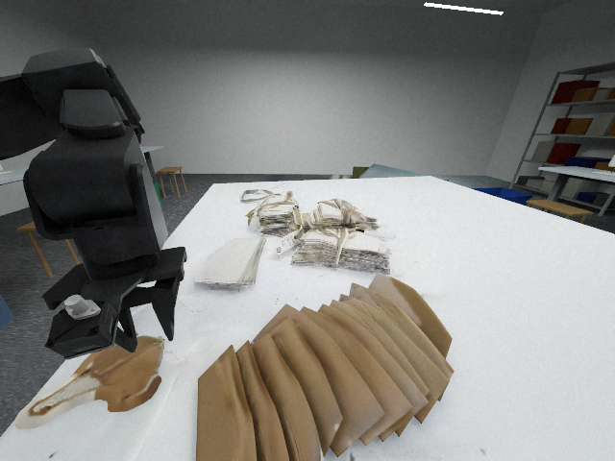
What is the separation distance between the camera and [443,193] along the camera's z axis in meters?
0.97

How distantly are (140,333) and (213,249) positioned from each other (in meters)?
0.23

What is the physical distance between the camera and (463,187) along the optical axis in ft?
3.51

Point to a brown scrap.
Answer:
[120,369]

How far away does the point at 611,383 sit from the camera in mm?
255

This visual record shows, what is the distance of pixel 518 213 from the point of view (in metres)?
0.76

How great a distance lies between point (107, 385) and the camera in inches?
9.44

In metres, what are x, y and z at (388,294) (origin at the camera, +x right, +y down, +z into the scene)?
(0.128, 0.101, 0.350)

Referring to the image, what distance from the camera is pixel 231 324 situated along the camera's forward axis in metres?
0.32

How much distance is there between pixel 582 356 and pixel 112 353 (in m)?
0.59

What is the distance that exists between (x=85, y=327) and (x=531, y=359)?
1.499 feet

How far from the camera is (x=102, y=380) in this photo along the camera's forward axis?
24.3 cm

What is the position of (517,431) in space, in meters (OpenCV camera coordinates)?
(0.202, 0.194, 0.213)

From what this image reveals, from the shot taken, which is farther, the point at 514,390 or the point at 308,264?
the point at 308,264

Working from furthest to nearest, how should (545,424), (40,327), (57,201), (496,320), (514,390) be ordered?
(40,327) → (496,320) → (514,390) → (545,424) → (57,201)

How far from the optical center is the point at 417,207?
79.4 cm

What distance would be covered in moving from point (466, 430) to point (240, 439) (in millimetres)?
211

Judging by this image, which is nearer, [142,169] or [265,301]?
[142,169]
